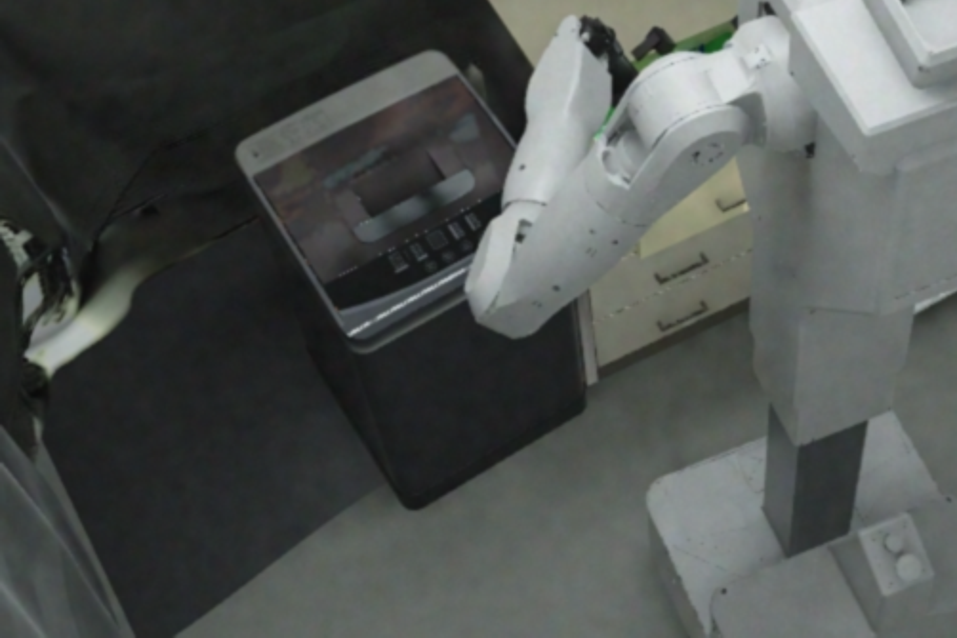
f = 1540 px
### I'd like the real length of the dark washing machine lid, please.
That's around 0.41 meters.

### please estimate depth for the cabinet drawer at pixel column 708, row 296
About 3.20 meters from the camera.

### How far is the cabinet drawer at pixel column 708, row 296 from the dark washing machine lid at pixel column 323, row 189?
It comes to 0.89 meters.

